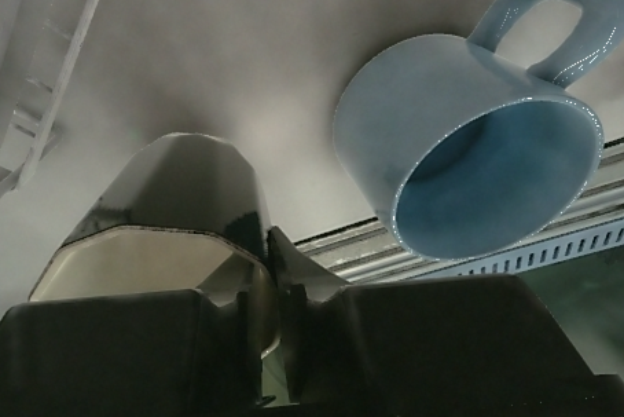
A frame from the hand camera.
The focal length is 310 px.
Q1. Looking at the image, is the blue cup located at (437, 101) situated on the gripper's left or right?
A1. right

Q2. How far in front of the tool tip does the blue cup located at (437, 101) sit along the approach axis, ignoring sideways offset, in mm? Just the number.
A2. 27

